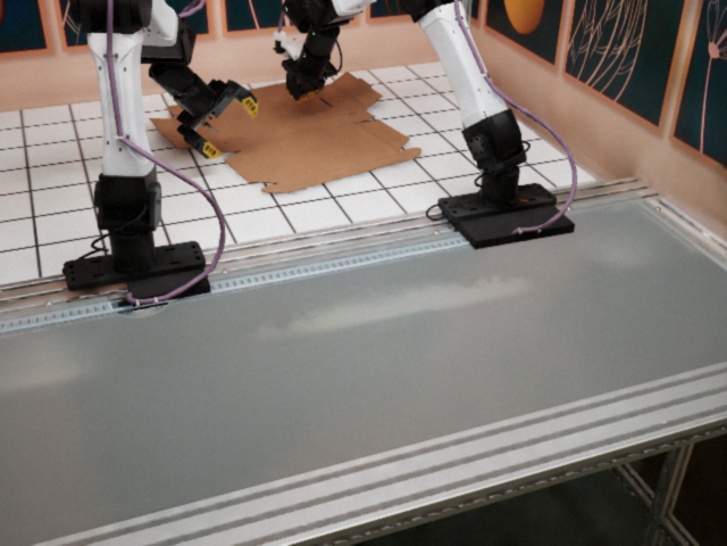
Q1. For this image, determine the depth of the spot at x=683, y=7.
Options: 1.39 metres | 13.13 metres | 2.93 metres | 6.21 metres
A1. 1.39 metres

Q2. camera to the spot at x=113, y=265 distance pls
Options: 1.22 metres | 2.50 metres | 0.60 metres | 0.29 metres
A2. 1.22 metres

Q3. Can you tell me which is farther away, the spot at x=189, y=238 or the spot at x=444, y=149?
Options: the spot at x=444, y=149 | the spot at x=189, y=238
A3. the spot at x=444, y=149

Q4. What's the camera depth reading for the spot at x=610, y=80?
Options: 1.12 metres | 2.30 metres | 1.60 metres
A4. 1.60 metres

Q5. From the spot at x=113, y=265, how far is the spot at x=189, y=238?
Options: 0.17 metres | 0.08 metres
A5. 0.17 metres

